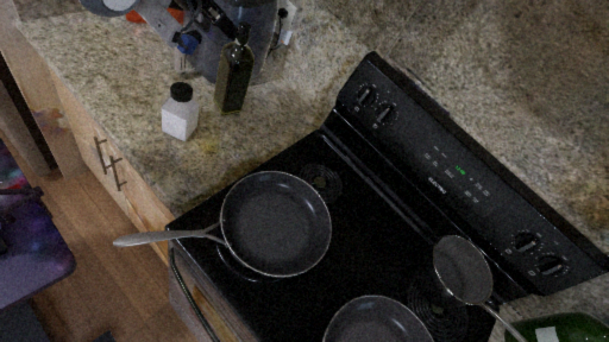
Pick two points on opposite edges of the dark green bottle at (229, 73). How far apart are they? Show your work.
Physical size ≈ 9.6 cm
Edge pixels: (217, 72), (250, 77)
Size in the image = √((250 − 217)² + (77 − 72)²) = 33 px
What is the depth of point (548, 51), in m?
0.66
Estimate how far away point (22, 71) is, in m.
1.07
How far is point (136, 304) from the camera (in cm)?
144.5
